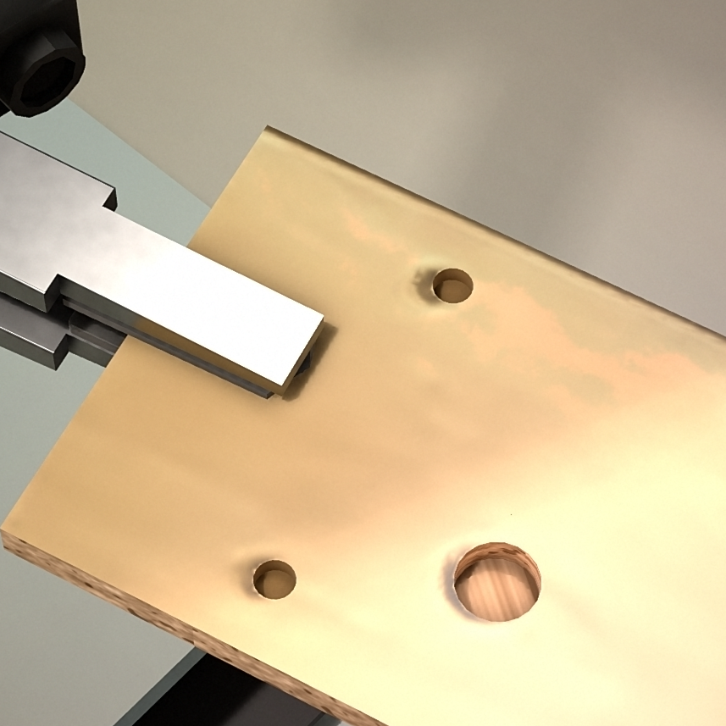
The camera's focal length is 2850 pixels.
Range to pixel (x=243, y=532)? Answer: About 47.5 centimetres.
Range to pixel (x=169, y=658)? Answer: About 147.1 centimetres.
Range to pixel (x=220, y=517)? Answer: About 47.6 centimetres.
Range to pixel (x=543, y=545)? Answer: About 47.4 centimetres.
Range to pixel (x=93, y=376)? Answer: About 155.4 centimetres.
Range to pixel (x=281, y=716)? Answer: About 159.4 centimetres.
